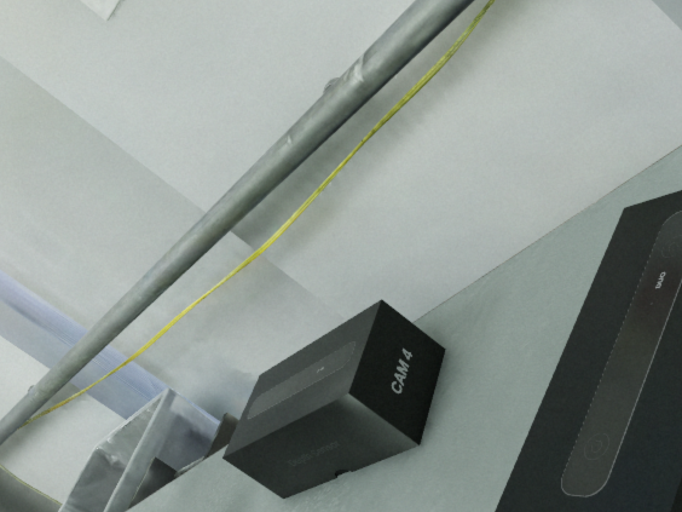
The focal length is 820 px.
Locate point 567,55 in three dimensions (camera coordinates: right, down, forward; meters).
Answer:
(0.239, -0.212, 0.882)

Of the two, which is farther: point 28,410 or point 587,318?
point 28,410

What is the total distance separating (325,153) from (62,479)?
1.387 meters

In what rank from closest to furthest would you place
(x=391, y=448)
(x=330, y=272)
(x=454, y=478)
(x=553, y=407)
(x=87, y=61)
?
(x=553, y=407) < (x=454, y=478) < (x=391, y=448) < (x=87, y=61) < (x=330, y=272)

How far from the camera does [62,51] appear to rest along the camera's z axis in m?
1.073

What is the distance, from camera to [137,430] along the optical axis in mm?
1690

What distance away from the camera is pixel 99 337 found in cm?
137.1

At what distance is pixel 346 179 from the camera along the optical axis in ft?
3.570

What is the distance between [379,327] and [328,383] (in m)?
0.062

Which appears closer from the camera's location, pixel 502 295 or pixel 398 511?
pixel 398 511

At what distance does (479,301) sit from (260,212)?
1.694 feet

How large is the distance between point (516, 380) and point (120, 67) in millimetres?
706

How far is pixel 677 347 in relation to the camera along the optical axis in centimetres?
37.7

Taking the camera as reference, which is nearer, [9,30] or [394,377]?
[394,377]

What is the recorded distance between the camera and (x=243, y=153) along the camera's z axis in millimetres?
1107

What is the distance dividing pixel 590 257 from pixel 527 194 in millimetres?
399

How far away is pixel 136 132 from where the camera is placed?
3.732ft

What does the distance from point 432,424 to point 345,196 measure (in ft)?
1.644

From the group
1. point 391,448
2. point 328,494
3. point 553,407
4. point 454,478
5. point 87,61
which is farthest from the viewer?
point 87,61

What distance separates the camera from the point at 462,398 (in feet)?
2.131

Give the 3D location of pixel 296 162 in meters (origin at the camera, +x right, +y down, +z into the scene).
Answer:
(-0.053, -0.112, 0.984)

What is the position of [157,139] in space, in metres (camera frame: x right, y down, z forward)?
(-0.256, -0.162, 1.135)

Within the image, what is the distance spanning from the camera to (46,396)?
157.8cm
